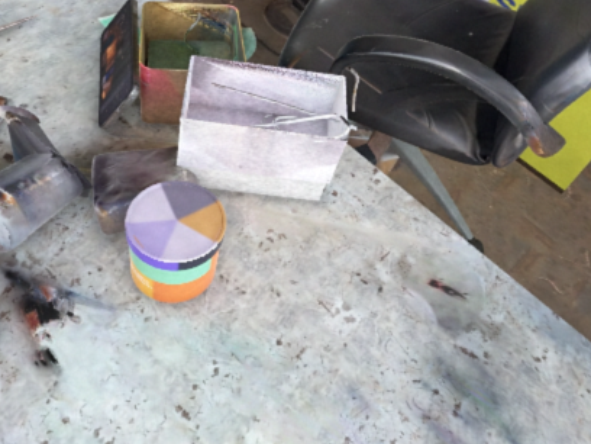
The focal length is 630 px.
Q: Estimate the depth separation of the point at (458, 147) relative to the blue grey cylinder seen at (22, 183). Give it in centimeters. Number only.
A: 71.5
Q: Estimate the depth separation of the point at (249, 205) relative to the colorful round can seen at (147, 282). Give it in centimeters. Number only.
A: 10.6
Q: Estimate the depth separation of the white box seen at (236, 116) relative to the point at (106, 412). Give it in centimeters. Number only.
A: 15.6
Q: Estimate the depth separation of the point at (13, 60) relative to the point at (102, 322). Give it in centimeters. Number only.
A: 15.8
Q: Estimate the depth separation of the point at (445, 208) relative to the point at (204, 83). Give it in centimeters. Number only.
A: 100.3
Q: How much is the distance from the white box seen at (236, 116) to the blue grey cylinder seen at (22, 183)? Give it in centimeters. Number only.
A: 25.5
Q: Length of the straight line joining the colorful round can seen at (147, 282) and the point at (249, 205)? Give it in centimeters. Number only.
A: 16.2
